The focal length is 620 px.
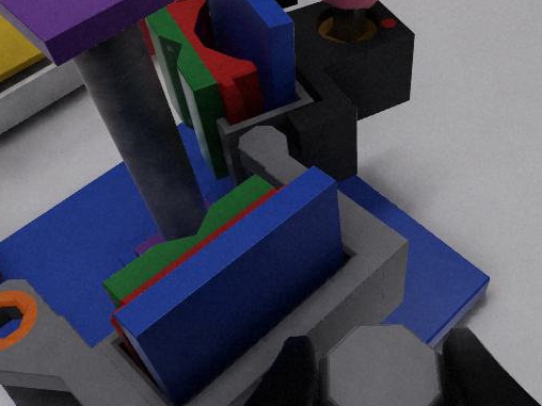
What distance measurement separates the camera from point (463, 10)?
1.066 ft

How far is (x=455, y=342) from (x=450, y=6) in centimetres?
26.3

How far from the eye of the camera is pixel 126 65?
0.140 m

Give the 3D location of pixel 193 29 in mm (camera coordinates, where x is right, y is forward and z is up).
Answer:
(-22, 189, 51)

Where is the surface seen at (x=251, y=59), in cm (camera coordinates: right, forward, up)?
(-0.5, 18.5, 4.2)

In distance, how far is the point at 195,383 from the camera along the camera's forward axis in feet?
0.419

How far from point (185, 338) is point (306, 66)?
4.02 inches

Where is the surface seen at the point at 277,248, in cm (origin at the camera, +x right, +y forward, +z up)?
(0.2, 12.3, -0.9)

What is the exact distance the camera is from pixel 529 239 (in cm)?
23.9

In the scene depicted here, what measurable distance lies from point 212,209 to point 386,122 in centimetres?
16.2

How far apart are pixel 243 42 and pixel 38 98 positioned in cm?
15.3

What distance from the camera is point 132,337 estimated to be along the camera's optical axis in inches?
4.32

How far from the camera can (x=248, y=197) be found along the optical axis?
144 millimetres

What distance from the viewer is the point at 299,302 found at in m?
0.140

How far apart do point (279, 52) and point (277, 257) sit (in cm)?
6.7

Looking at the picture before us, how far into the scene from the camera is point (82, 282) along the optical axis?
24.0cm

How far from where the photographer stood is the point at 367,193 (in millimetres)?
247
